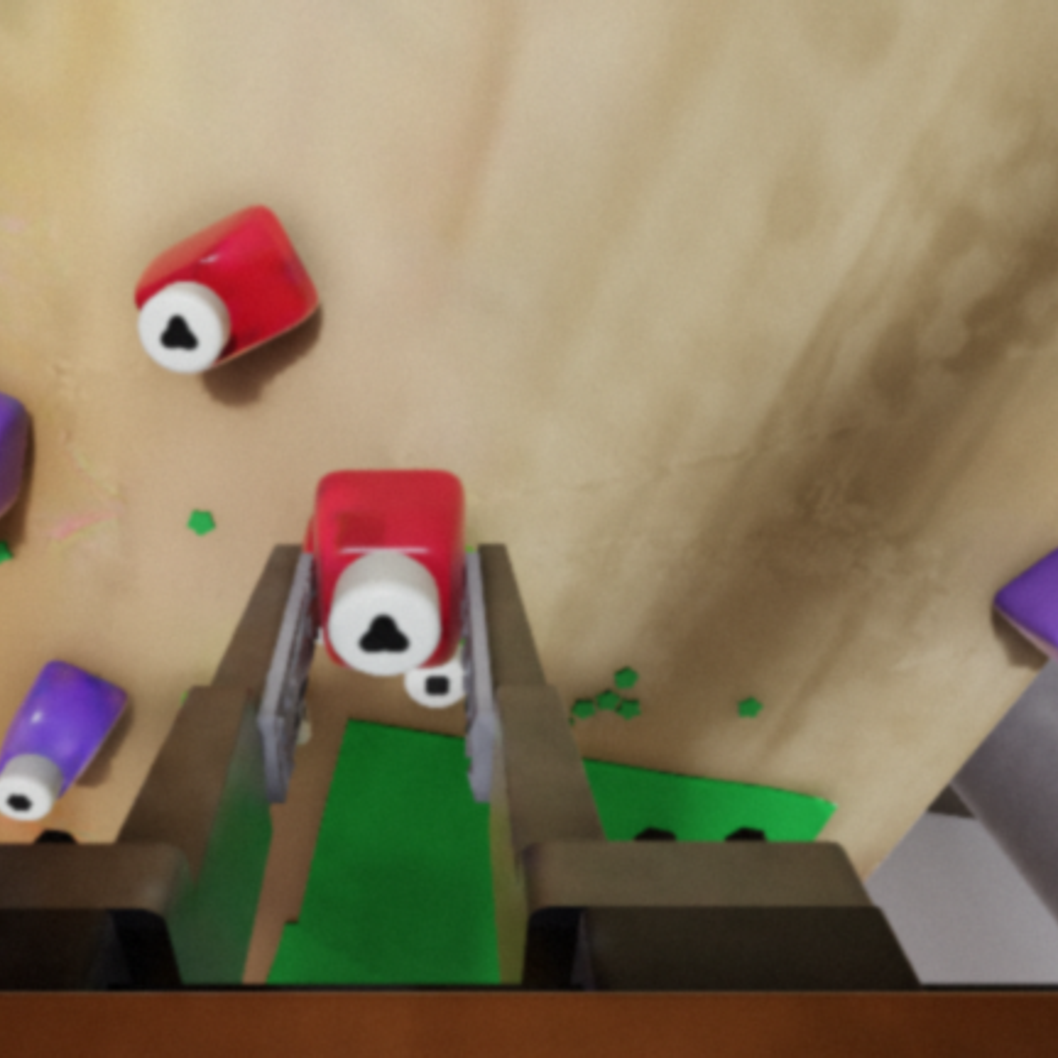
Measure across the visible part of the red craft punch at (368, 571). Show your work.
Physical span ≈ 2.2 cm
Opposite edges: (316, 571), (462, 571)
Span in the image = 462 - 316 = 146 px
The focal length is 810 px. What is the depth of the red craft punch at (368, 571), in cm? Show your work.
Depth = focal length · physical span / span in the image = 810 · 2.2 / 146 = 12.2 cm
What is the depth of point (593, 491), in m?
0.201
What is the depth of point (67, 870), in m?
0.065
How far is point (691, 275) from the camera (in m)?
0.176
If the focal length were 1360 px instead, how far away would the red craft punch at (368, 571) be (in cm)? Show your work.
Depth = focal length · physical span / span in the image = 1360 · 2.2 / 146 = 20.5 cm
